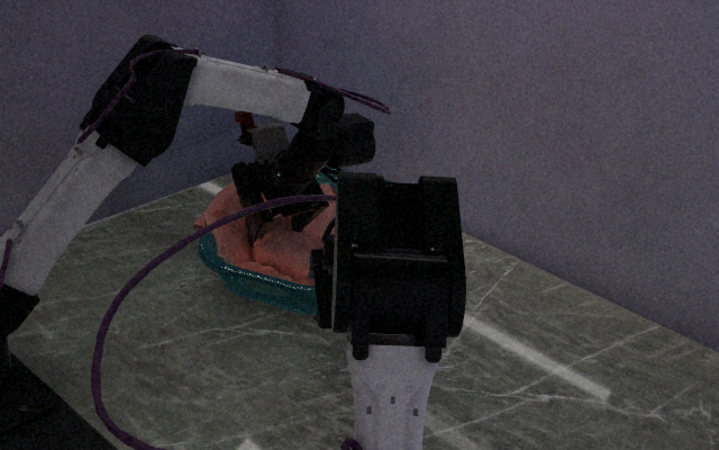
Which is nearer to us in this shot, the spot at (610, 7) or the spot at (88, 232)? The spot at (610, 7) is closer to the camera.
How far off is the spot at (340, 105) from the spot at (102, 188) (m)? Around 0.328 metres, point to point.
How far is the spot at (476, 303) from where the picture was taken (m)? I'd say 1.175 metres.
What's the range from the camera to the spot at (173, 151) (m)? About 1.430 metres from the camera.
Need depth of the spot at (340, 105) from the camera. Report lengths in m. 1.036 metres or so.
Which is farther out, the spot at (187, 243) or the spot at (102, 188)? The spot at (102, 188) is further.
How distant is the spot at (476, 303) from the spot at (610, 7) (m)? roughly 0.460 metres
